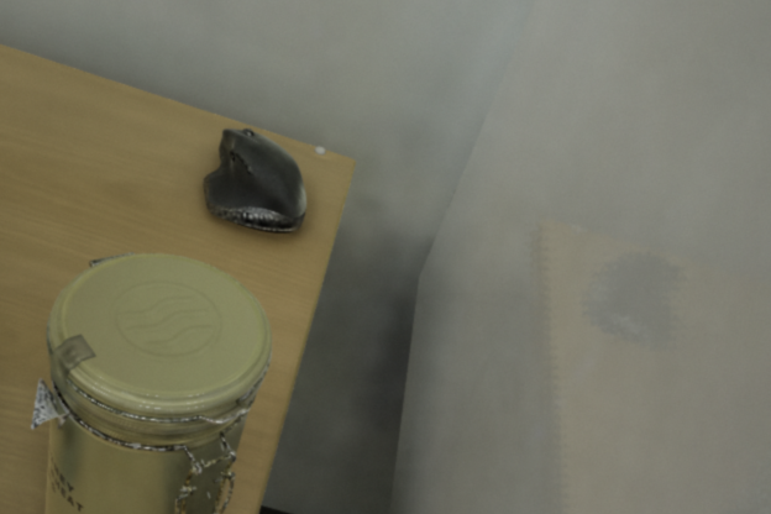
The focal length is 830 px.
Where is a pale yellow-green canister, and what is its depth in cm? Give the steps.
Pixel: (147, 330)
Edge pixels: (36, 401), (235, 459)
Size in the image = sqrt((235 - 36)**2 + (459 - 401)**2) = 207 px
Real size ~ 8.6 cm
Depth = focal length * real size / size in the image = 830 * 8.6 / 207 = 34.5 cm
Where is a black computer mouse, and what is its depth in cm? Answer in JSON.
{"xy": [256, 194], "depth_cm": 68.1}
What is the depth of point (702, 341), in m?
0.237
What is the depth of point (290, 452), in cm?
127.3
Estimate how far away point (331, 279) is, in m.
1.049
